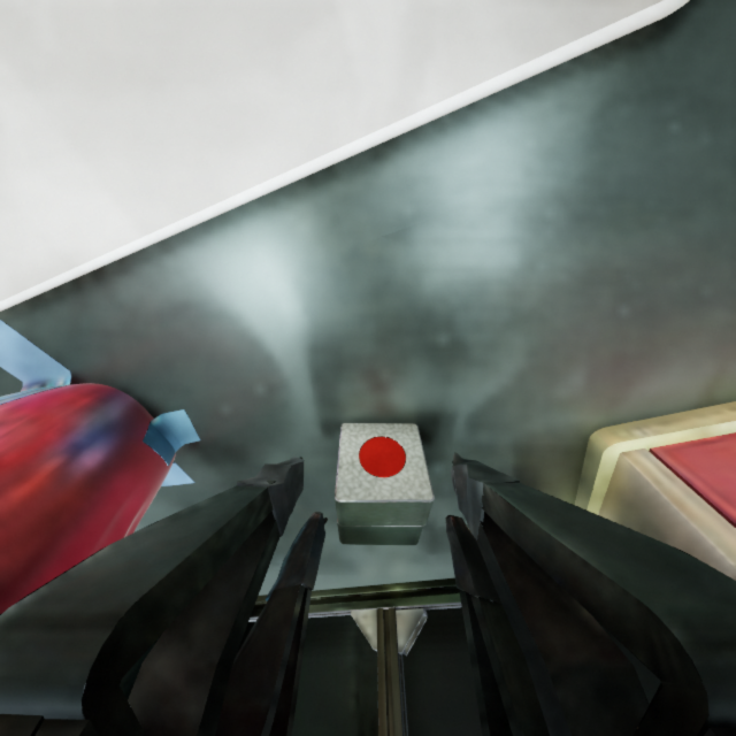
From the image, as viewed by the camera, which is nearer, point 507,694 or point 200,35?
point 200,35

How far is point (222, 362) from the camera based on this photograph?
0.100 m

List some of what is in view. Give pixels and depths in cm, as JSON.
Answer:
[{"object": "sushi slice", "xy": [383, 481], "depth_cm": 9.4}]

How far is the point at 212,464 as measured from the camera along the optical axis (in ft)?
0.461

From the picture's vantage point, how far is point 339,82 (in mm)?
52

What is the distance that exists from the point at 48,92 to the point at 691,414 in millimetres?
239

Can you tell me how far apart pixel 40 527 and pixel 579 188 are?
0.180 metres

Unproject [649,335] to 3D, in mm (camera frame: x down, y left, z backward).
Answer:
(-12, -106, -91)

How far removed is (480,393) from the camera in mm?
109

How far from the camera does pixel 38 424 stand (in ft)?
0.271

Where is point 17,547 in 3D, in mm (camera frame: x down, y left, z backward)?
(49, 95, -66)

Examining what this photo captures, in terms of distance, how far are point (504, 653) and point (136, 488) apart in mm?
147

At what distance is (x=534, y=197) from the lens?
67mm

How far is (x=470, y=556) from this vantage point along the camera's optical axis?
103mm

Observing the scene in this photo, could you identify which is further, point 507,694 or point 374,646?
point 374,646

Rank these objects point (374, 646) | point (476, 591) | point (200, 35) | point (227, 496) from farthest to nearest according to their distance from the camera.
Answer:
point (374, 646) > point (476, 591) > point (227, 496) > point (200, 35)

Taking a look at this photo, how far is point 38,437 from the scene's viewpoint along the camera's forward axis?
0.080m

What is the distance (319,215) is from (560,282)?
0.080m
